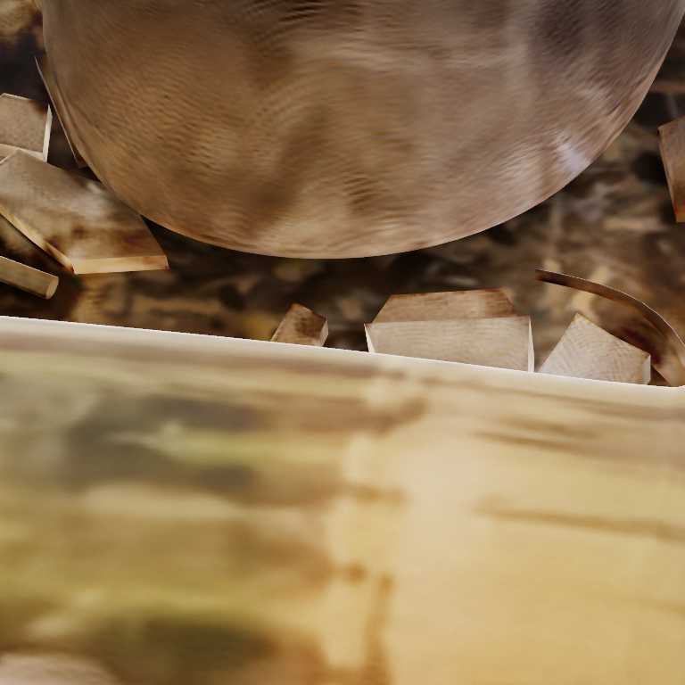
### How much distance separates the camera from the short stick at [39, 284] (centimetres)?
64

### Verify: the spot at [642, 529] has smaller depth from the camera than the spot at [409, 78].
Yes.

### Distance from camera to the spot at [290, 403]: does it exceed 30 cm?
Yes.

